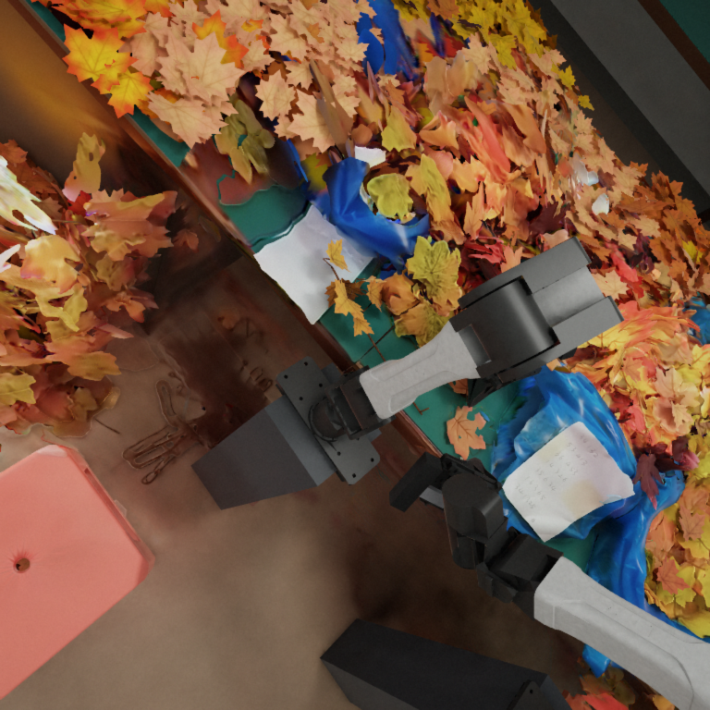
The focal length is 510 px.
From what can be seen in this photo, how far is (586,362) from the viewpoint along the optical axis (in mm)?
989

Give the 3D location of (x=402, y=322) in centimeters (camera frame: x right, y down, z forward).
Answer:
(8.3, -5.7, 89.4)

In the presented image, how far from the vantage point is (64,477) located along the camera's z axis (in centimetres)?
83.2

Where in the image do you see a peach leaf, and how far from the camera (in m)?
(458, 423), 0.889 m

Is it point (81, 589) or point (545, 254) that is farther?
point (81, 589)

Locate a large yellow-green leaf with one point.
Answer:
[425,266]

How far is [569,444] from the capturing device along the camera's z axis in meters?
0.85

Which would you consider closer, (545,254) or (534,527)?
(545,254)

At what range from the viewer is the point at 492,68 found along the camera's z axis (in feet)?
3.65

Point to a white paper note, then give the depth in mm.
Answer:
(551, 484), 857 mm

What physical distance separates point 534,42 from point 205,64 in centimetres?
87.0

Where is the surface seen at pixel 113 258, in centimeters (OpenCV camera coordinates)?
(-42.4, -16.9, 89.5)

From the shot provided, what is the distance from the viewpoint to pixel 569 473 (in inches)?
33.60

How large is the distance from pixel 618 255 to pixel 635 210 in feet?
0.68

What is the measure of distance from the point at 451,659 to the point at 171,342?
1.04 metres

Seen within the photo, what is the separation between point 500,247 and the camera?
95.2cm

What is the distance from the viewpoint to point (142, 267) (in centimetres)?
106.8

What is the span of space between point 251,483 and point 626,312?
30.82 inches

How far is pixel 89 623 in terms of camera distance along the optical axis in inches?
31.04

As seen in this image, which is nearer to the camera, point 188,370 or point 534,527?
point 534,527
